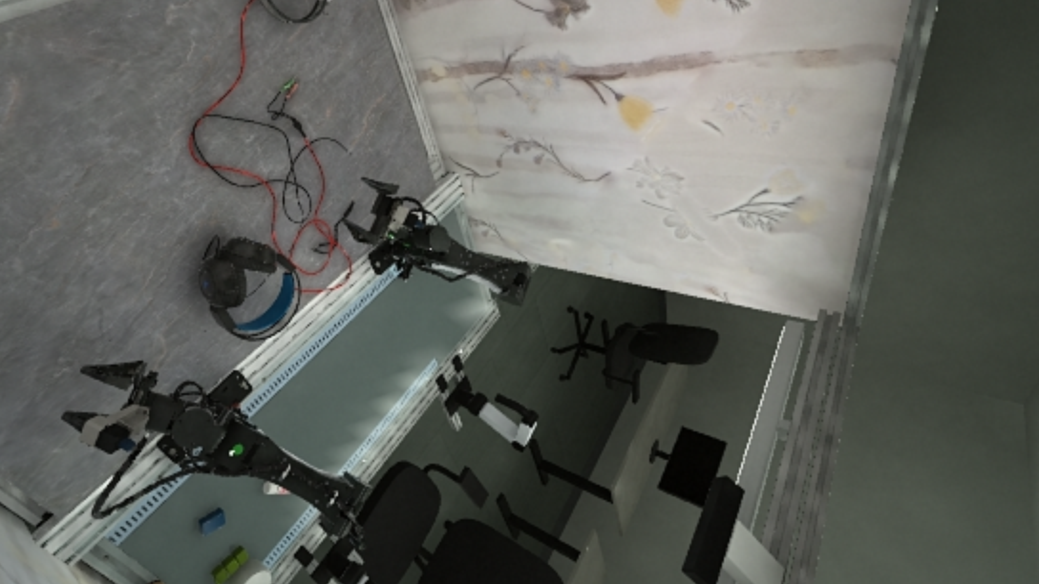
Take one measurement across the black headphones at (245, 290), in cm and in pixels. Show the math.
True span ≈ 18.2 cm
Endpoints: (226, 329), (269, 245)
Span in the image = √((269 − 226)² + (329 − 245)²) = 94 px
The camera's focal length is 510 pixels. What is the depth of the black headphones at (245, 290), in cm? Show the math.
Depth = focal length × true span / span in the image = 510 × 18.2 / 94 = 98.7 cm
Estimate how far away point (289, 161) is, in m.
1.123
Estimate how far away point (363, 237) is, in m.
1.094
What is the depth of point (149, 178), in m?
0.912
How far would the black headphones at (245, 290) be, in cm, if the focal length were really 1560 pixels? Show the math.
Depth = focal length × true span / span in the image = 1560 × 18.2 / 94 = 302.0 cm
